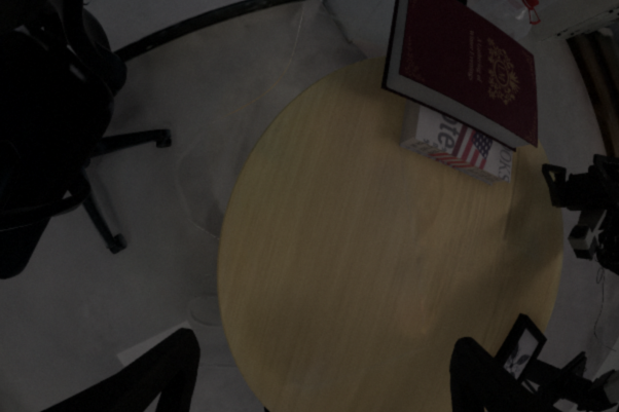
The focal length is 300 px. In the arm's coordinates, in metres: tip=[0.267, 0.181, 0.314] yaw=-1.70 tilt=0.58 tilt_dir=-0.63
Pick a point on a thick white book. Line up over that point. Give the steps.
Thick white book: pixel (479, 149)
Spot straight below the gripper: (265, 258)
Error right in the picture ≈ 0.252 m
Error up in the picture ≈ 0.140 m
Picture right, in the arm's axes = (cos(yaw), sin(yaw)) = (cos(-1.70), sin(-1.70)) = (-0.129, -0.992)
Picture up, in the arm's axes = (-sin(yaw), cos(yaw)) = (0.992, -0.129)
Move = error right · picture right + error up · picture up = 0.252 · (-0.129, -0.992) + 0.140 · (0.992, -0.129) = (0.106, -0.268) m
New position = tip + move = (0.267, 0.181) + (0.106, -0.268) = (0.373, -0.087) m
Length of the move = √(0.106² + (-0.268)²) = 0.288 m
Lined up before the move (within 0.02 m)? 0.288 ≥ 0.02, so no
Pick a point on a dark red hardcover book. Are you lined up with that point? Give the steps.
Dark red hardcover book: pixel (438, 30)
Spot straight below the gripper: (265, 258)
Error right in the picture ≈ 0.164 m
Error up in the picture ≈ 0.262 m
Picture right, in the arm's axes = (cos(yaw), sin(yaw)) = (cos(-1.70), sin(-1.70)) = (-0.129, -0.992)
Picture up, in the arm's axes = (-sin(yaw), cos(yaw)) = (0.992, -0.129)
Move = error right · picture right + error up · picture up = 0.164 · (-0.129, -0.992) + 0.262 · (0.992, -0.129) = (0.239, -0.196) m
New position = tip + move = (0.267, 0.181) + (0.239, -0.196) = (0.506, -0.015) m
Length of the move = √(0.239² + (-0.196)²) = 0.309 m
Lined up (within 0.02 m)? 0.309 ≥ 0.02, so no
